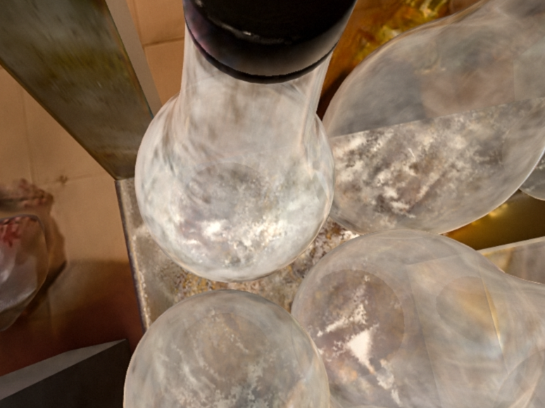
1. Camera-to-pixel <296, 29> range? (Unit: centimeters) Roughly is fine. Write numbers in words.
eight centimetres
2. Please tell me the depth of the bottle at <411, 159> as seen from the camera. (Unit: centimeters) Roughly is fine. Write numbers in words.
twenty-two centimetres
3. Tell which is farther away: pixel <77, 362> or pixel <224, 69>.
pixel <77, 362>
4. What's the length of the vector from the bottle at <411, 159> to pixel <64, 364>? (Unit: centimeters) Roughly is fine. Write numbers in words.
seventy-nine centimetres
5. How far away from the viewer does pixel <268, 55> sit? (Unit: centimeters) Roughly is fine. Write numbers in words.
nine centimetres
